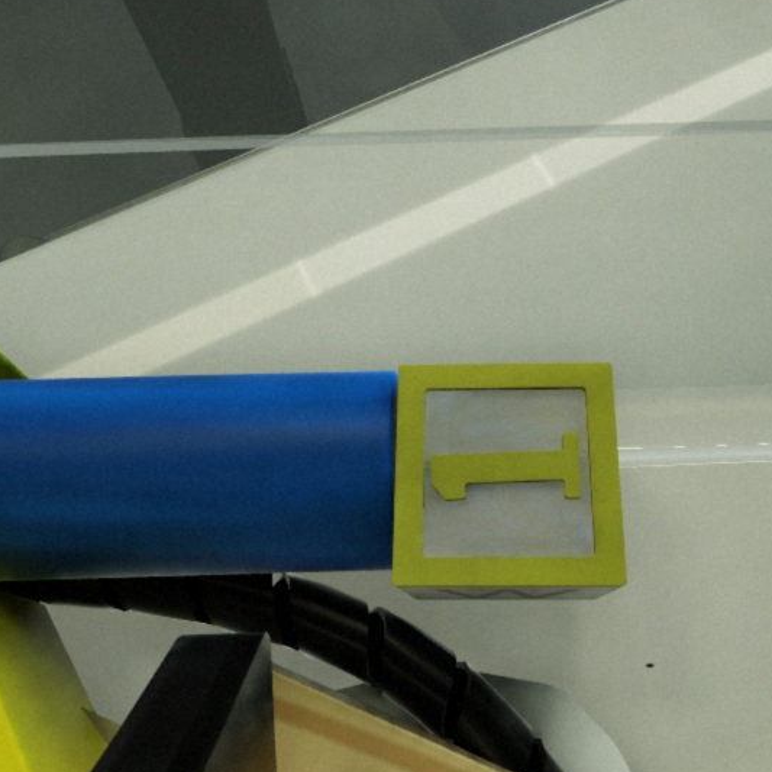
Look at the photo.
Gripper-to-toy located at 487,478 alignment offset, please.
Left by 0.2 inches / up by 0.4 inches.

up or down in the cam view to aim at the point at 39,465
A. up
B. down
A. up

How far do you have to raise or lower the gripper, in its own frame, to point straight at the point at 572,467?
Up by 0.5 inches.

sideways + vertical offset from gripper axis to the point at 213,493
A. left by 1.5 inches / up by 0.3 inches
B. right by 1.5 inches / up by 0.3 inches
A. left by 1.5 inches / up by 0.3 inches

